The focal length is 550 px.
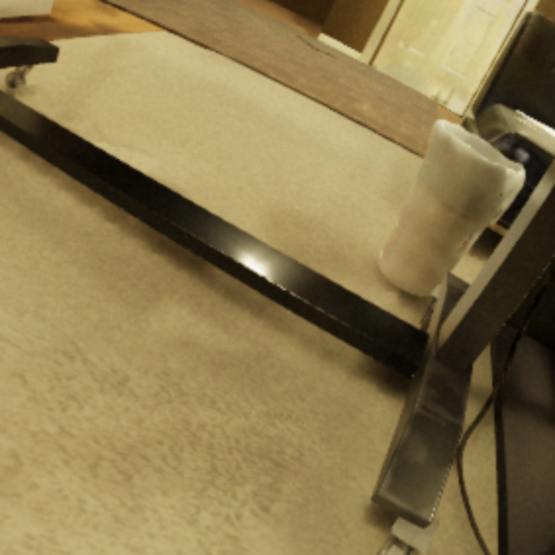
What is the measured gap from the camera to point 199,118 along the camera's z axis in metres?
1.512

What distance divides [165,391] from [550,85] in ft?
5.665

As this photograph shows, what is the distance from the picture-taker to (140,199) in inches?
33.25

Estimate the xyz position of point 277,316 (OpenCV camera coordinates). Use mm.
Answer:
(0, 65, 914)

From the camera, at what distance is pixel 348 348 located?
3.027ft

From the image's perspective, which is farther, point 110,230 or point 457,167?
point 457,167

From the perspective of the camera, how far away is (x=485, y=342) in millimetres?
705

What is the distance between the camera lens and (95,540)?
0.482 metres

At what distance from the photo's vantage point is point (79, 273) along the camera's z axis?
78.9cm

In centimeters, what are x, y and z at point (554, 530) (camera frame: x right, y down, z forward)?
(40.2, 38.4, 68.8)

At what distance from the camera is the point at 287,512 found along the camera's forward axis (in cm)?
60.4

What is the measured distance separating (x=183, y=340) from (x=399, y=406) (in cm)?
35.3

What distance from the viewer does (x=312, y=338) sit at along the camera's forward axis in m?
0.905

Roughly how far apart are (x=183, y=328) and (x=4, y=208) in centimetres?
36.1

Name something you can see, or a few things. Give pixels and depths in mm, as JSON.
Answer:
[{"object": "lined waste bin", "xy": [408, 259], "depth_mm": 1122}]

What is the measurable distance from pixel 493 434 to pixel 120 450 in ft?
2.044
